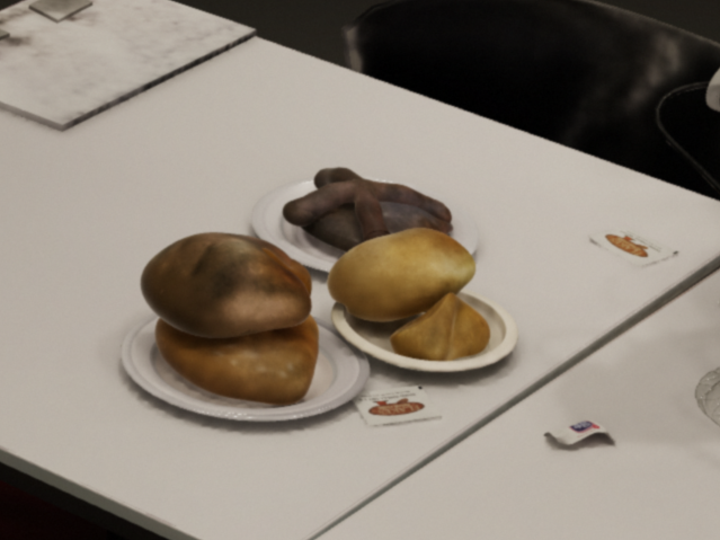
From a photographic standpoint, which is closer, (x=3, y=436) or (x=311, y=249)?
(x=3, y=436)

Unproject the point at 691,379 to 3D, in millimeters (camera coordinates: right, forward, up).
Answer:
(258, 2554, -85)

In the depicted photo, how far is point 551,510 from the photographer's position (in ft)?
7.736

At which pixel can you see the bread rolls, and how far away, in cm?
[388, 284], 252.7 cm

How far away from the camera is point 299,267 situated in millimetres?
2493

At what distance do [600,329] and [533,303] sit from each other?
0.063 meters

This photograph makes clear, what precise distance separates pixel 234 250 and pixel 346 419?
0.496 feet

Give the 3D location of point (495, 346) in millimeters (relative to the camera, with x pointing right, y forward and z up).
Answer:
(105, 2559, -60)

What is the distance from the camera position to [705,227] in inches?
110.28

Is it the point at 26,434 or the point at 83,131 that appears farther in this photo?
the point at 83,131

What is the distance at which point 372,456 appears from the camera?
2404mm

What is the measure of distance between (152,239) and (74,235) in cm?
6.3

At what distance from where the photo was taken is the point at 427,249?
8.344 ft

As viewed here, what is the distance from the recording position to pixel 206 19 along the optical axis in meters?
3.086

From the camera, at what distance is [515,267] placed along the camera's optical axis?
8.856 feet

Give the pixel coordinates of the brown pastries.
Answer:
(225,279)

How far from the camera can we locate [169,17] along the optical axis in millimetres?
3083

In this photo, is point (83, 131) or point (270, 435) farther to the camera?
point (83, 131)

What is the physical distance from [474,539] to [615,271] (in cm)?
45.9
